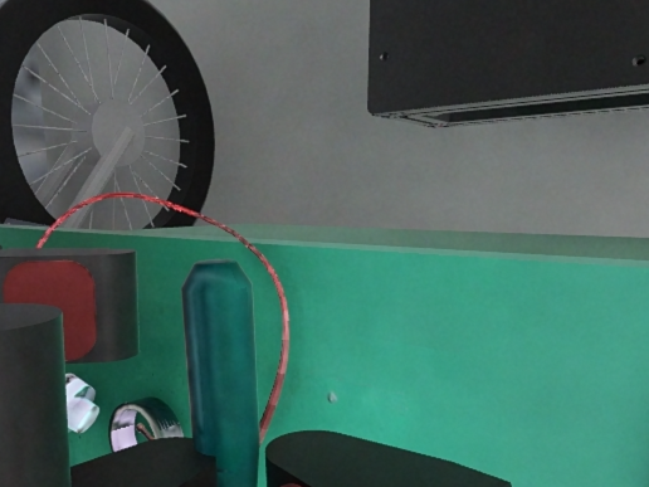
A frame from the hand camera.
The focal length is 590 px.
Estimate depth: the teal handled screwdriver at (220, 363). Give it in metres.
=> 0.140 metres
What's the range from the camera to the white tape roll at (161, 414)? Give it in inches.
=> 13.3 inches
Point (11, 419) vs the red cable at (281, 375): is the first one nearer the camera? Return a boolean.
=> True
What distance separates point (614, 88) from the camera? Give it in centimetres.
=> 56.3 centimetres
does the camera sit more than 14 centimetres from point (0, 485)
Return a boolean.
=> False
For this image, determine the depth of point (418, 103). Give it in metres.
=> 0.655 metres
